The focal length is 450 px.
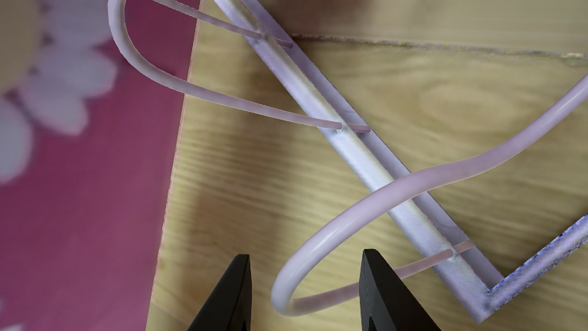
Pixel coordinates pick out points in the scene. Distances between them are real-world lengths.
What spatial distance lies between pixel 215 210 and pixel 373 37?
0.621ft

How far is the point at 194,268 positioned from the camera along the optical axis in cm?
39.4

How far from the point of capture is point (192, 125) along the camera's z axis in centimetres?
40.5

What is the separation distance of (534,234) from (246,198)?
0.207 metres

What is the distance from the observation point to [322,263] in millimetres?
317

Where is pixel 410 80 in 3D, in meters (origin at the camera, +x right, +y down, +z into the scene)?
(0.074, -0.054, 0.285)

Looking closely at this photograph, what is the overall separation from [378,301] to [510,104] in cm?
20.2

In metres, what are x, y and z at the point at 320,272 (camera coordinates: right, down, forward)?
(0.019, 0.075, 0.317)

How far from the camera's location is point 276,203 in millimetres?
343

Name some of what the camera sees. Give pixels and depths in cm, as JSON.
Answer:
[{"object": "wire rack", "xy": [437, 248], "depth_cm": 23.2}]

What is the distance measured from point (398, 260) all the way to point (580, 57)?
0.493ft

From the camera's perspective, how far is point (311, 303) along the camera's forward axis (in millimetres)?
117

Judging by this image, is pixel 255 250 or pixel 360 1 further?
pixel 255 250

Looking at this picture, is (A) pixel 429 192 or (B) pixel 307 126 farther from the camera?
(B) pixel 307 126

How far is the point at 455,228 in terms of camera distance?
26.1 cm

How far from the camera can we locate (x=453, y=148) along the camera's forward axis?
0.267 metres

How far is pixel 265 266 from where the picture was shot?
347 millimetres

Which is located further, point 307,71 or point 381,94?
point 307,71
